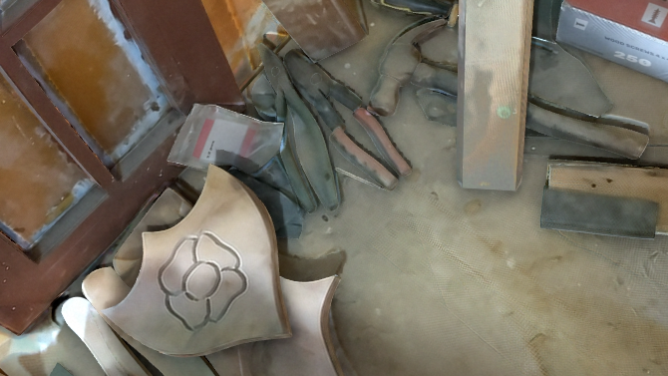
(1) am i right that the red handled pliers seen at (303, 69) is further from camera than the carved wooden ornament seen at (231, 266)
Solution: Yes
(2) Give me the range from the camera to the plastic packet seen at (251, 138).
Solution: 38.3 inches
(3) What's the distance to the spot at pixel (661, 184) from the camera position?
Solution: 35.4 inches
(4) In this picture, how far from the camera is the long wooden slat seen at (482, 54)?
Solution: 33.5 inches
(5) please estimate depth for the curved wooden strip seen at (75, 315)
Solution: 36.0 inches
